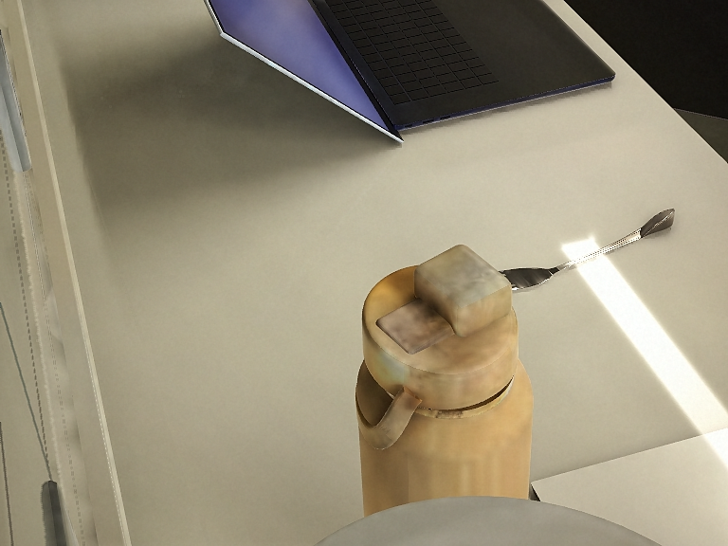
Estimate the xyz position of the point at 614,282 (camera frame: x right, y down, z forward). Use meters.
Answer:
(0.202, 0.007, 1.000)

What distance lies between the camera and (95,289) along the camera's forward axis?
1.021m

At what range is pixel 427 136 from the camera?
118.9cm

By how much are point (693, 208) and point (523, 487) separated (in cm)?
50.0

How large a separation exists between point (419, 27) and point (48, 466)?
0.976 m

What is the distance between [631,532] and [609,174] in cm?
76.9

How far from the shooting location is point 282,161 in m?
1.164

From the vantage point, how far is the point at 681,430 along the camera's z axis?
2.839 feet

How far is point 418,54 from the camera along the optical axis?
129.7 centimetres

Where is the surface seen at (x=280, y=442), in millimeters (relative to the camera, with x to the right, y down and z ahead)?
(-59, 119, 873)

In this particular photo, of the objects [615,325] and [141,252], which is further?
[141,252]

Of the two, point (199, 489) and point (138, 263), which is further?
point (138, 263)

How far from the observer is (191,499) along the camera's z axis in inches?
32.86

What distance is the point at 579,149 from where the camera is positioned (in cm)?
115.8

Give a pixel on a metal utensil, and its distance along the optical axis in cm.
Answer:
(526,274), 100.9 cm

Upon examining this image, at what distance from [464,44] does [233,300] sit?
456 millimetres

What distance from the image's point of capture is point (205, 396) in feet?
2.998

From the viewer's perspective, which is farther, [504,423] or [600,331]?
[600,331]
